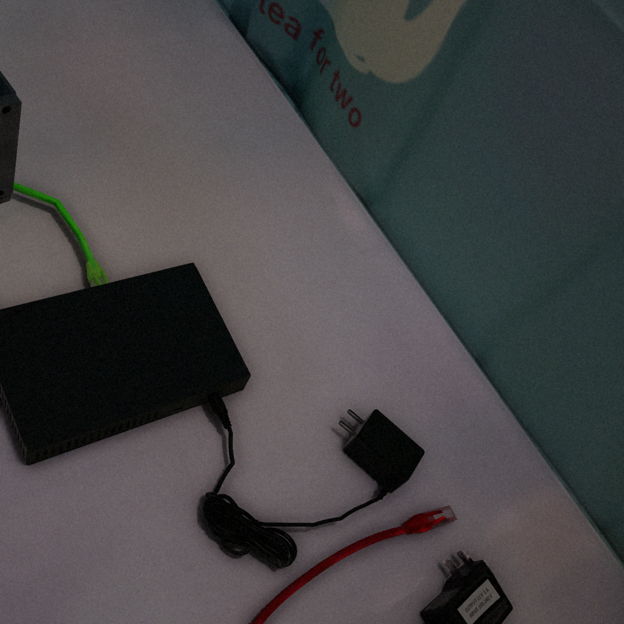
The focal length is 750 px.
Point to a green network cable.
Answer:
(86, 253)

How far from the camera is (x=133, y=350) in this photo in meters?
0.513

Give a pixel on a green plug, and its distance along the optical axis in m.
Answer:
(98, 276), 0.539 m

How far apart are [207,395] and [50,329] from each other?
0.114 metres

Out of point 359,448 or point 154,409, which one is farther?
point 359,448

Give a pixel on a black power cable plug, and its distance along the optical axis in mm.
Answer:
(217, 410), 520 mm

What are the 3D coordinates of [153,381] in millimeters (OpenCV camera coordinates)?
(-107, 47, 507)

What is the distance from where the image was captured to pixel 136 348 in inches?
20.27

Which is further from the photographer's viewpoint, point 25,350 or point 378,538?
point 378,538

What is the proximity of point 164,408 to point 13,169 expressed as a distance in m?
0.179

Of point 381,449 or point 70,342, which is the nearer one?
point 70,342

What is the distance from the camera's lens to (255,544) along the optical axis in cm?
48.3

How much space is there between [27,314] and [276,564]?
23.3 centimetres

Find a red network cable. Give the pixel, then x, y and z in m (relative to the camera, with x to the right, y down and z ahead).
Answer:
[400, 529], at (0.062, 0.154, 0.531)

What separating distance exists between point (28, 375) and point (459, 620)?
0.323m

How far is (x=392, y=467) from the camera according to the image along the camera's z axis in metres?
0.532

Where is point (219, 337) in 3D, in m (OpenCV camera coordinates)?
(-0.067, 0.018, 0.542)

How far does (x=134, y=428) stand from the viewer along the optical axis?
1.667 feet

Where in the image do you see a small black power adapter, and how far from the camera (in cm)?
[371,447], 53.4 cm

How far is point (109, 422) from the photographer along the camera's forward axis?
0.482m

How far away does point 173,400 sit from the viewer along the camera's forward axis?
0.505 meters

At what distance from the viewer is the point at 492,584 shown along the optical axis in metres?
0.516
